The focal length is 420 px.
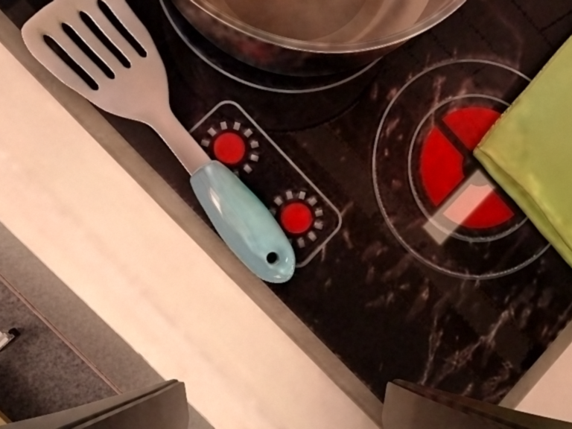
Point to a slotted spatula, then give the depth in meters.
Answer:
[231, 198], 0.149 meters

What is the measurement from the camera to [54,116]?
0.154 m

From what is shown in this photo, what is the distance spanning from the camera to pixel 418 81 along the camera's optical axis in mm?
172

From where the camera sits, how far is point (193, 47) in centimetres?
15.8

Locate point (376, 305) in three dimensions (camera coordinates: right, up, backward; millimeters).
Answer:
(36, -36, -166)

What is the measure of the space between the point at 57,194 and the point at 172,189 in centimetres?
4.3

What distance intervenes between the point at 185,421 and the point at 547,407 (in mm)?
167

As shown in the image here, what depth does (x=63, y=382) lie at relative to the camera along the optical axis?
744 mm

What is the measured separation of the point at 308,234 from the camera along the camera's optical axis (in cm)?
16.3

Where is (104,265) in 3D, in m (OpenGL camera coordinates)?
(-0.068, -0.019, -0.155)

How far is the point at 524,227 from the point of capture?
0.578ft

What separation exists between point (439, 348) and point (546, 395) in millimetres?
55

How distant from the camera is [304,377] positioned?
0.165 m

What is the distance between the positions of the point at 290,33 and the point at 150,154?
7.2 centimetres

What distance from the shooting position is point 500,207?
175 millimetres
